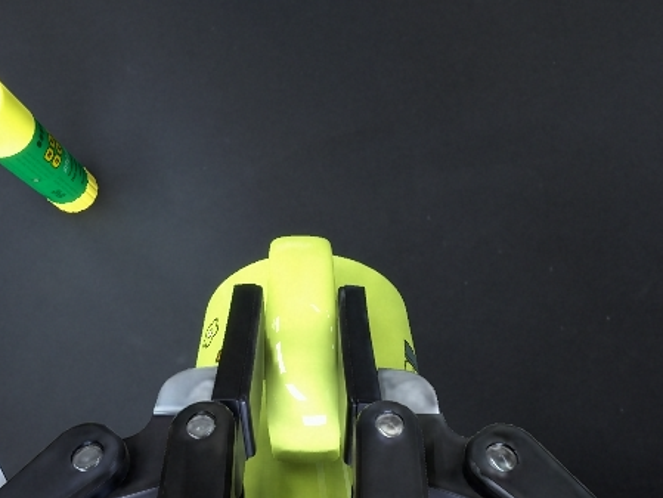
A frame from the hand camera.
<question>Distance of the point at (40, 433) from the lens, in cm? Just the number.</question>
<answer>30.7</answer>
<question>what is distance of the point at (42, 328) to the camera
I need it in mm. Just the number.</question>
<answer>323</answer>
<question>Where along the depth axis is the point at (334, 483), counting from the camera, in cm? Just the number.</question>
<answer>13.0</answer>
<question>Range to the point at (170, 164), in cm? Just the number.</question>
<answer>35.6</answer>
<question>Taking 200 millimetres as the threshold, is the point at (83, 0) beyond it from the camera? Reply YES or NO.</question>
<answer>YES</answer>
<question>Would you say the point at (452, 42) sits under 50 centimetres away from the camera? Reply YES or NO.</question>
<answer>YES</answer>
